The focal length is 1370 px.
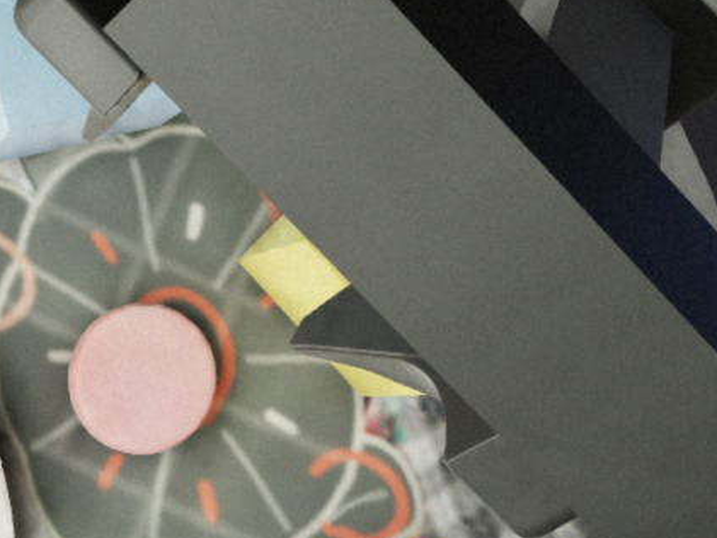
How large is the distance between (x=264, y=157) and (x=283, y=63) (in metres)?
0.011

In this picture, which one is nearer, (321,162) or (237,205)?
(321,162)

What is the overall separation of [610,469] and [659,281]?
0.075 feet

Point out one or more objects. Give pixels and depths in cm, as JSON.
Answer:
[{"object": "pink cookie", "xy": [142, 368], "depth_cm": 41.4}]

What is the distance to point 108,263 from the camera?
1.383 feet

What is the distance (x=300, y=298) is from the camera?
42.3cm

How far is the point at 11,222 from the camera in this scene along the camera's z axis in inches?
16.16

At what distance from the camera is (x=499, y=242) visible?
138 millimetres

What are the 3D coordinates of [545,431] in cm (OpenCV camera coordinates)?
(2.0, 1.7, 14.8)

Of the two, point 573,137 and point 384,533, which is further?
point 384,533

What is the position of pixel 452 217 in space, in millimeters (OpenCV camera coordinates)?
(9, -5, 138)

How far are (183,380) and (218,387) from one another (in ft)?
0.059

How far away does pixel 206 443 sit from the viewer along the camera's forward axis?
1.410ft

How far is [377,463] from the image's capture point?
45.3cm

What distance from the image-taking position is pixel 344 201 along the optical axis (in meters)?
0.140

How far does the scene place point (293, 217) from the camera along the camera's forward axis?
0.467 ft

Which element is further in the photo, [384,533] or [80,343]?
[384,533]

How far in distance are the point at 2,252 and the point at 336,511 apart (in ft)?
0.442
